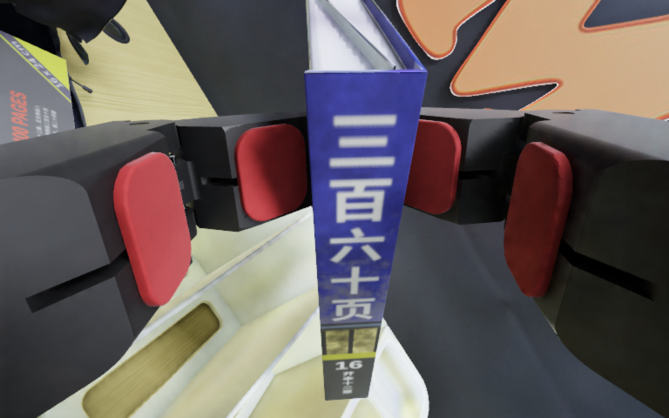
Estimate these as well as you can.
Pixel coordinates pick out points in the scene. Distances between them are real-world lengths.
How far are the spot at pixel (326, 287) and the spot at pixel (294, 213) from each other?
271 mm
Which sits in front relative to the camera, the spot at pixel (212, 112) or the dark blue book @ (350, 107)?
the dark blue book @ (350, 107)
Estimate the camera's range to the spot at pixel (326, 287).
146 mm
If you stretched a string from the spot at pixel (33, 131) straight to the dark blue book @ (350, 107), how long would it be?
393 mm
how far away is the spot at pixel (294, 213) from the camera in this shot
411 mm
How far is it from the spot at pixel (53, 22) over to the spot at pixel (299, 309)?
415 mm
